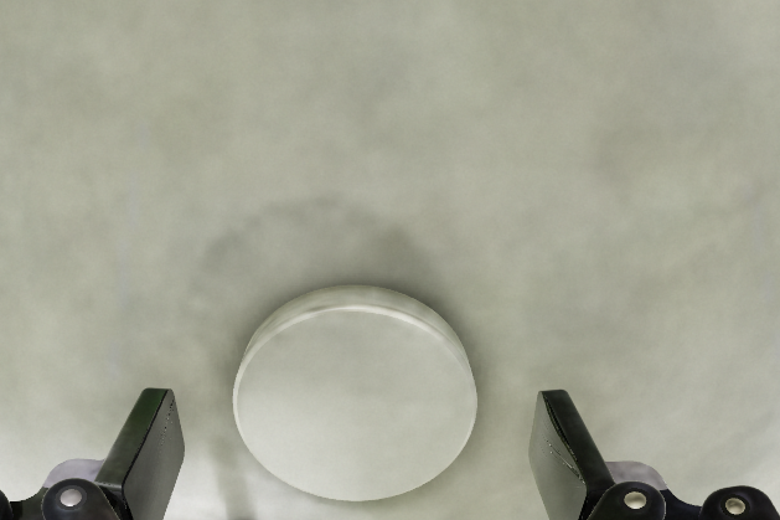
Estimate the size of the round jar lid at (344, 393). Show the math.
Real size: about 6.2 cm
Opposite edges: (233, 393), (476, 393)
Size in the image = 476 - 233 = 243 px
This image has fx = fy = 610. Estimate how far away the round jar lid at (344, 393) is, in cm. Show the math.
Depth = focal length * real size / size in the image = 610 * 6.2 / 243 = 15.6 cm
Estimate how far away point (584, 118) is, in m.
0.144
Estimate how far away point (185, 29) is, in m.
0.139
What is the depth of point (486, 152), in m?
0.146
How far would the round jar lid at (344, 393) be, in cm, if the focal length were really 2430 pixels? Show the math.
Depth = focal length * real size / size in the image = 2430 * 6.2 / 243 = 62.0 cm
